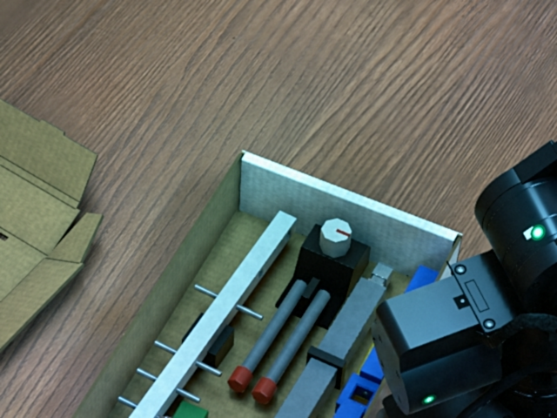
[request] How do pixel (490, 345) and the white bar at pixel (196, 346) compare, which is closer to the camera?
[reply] Pixel (490, 345) is in front.
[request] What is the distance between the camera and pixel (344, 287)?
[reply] It's 1.53 m away.
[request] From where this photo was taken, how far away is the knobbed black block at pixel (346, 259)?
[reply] 1.53 m from the camera.
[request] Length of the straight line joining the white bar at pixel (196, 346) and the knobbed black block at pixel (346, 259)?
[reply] roughly 0.13 m
